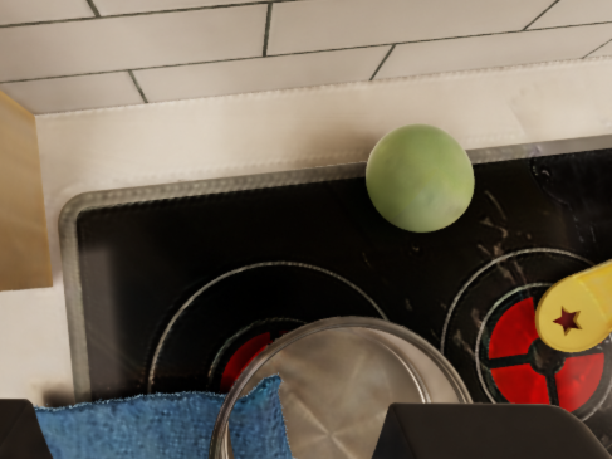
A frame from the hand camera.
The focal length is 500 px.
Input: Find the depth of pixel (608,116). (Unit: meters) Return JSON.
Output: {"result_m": 0.238}
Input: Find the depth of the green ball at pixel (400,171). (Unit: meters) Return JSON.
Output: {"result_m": 0.180}
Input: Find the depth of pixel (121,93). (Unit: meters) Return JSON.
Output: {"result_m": 0.196}
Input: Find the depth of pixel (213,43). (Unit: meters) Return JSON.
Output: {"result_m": 0.166}
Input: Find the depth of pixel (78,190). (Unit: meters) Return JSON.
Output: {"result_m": 0.204}
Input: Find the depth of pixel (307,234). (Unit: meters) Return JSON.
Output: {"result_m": 0.211}
